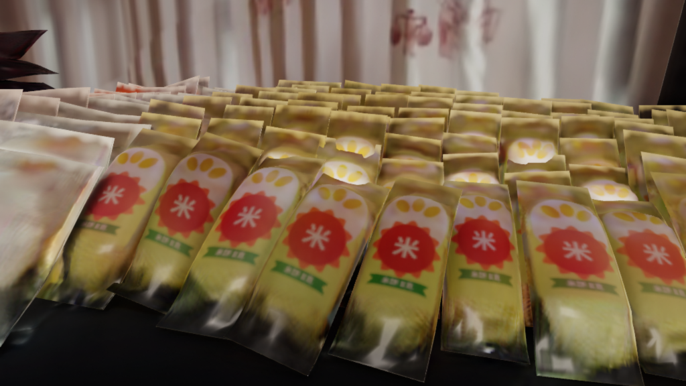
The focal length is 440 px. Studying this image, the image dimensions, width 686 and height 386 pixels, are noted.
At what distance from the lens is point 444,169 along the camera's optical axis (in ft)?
0.938

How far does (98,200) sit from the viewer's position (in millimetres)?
227

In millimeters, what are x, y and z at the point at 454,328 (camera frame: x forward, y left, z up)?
(198, -50, -60)

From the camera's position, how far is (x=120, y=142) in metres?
0.280

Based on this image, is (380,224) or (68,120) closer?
(380,224)

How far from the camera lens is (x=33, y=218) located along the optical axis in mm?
208

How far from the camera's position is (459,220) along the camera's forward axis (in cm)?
22.8

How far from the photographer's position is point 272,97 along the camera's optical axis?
0.366 metres

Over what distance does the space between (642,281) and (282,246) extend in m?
0.163

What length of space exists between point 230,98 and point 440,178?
0.557 ft

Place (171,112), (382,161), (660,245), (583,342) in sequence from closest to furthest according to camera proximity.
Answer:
1. (583,342)
2. (660,245)
3. (382,161)
4. (171,112)

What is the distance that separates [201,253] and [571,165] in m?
0.232

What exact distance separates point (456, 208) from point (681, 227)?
110mm

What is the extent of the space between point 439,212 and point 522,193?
0.182ft

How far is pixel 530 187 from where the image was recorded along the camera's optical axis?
0.812 ft

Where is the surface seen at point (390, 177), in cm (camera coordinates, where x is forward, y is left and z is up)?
(26.8, -2.9, 0.9)

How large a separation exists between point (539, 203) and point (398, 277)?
0.088 m

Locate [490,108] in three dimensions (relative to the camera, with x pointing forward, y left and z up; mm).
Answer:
(365, -121, 69)

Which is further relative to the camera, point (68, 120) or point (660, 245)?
point (68, 120)

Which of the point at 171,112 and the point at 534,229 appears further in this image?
the point at 171,112

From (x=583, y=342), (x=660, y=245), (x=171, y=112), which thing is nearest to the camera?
(x=583, y=342)

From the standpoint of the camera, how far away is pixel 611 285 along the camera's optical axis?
0.626 ft

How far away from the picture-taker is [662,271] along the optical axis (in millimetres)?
203
